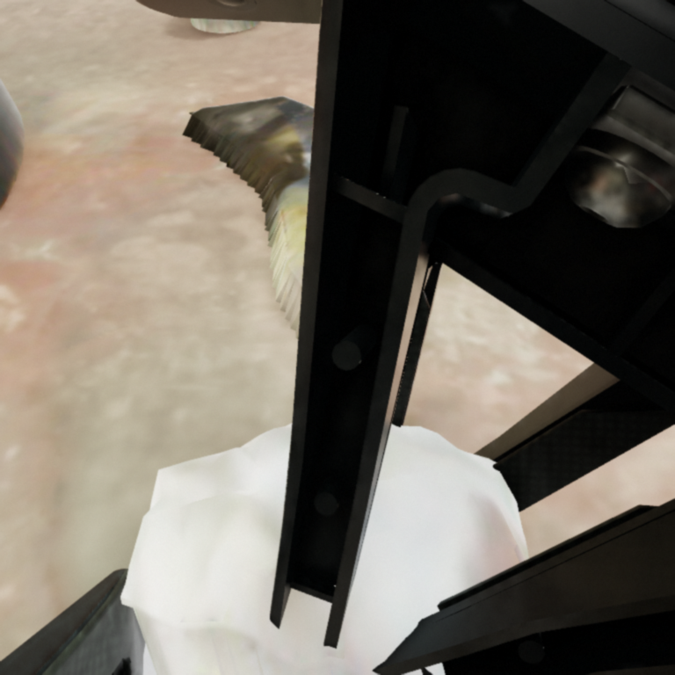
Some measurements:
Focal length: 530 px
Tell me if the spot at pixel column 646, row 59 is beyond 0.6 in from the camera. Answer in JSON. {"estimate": true}
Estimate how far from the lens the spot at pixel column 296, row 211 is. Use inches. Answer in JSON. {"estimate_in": 10.7}
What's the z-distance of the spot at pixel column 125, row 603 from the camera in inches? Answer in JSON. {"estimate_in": 2.7}
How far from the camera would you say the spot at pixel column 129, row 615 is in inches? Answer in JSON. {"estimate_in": 3.1}
